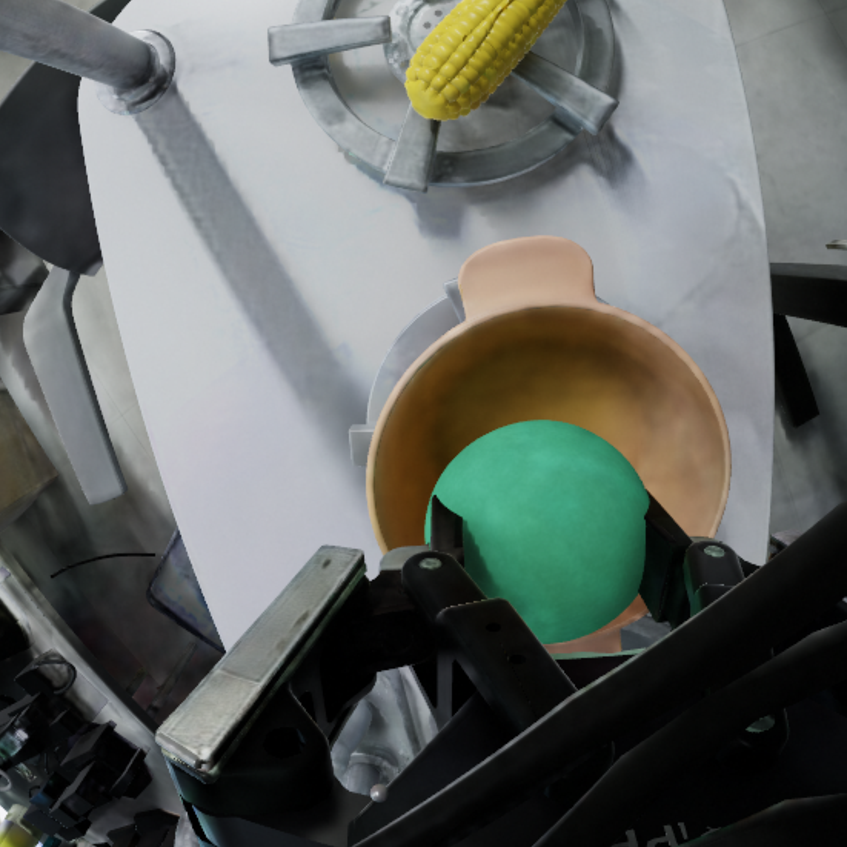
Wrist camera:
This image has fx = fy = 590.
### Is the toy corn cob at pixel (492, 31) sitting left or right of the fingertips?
left

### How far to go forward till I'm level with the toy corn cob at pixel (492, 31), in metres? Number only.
0.046

